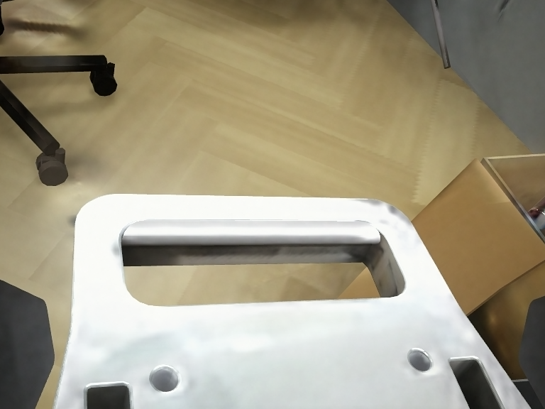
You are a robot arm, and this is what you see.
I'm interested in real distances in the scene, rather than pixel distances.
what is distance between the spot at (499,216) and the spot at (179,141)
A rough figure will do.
35 inches
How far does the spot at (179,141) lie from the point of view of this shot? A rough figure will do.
56 inches
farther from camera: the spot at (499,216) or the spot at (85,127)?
the spot at (85,127)
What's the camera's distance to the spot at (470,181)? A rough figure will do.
28 inches
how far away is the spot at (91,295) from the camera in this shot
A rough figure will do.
8 inches
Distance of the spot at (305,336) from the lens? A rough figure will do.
8 inches
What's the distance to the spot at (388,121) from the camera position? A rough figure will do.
67 inches
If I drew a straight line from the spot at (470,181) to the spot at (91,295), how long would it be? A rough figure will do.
23 inches
